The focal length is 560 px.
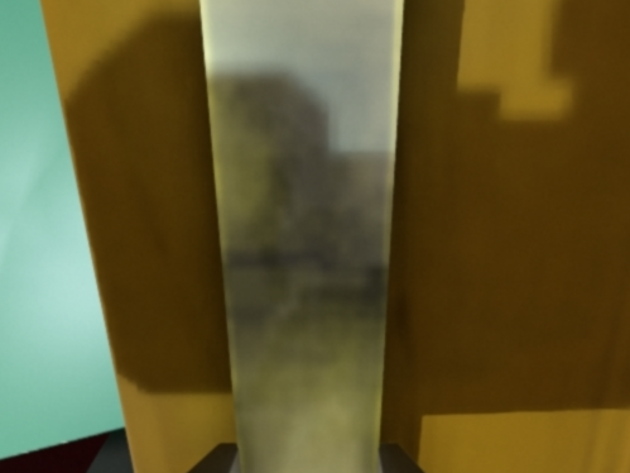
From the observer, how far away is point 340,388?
0.096 meters

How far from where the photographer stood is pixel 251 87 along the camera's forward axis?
3.23 inches

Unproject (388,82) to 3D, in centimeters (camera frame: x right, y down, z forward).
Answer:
(1.0, -2.0, 8.1)

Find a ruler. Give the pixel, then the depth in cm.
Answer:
(282,46), 8.1 cm

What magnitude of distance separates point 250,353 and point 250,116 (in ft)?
0.125

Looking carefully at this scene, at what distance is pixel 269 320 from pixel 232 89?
36 millimetres

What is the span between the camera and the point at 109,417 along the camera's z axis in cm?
46.0

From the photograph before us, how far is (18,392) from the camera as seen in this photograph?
45.7cm

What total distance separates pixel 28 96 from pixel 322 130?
0.371 m

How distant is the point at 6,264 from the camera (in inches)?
16.91

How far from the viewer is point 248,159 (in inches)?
3.35

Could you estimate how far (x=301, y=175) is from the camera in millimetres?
85

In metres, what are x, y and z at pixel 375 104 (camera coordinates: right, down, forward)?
(0.009, -0.018, 0.082)

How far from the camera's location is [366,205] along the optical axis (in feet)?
0.283
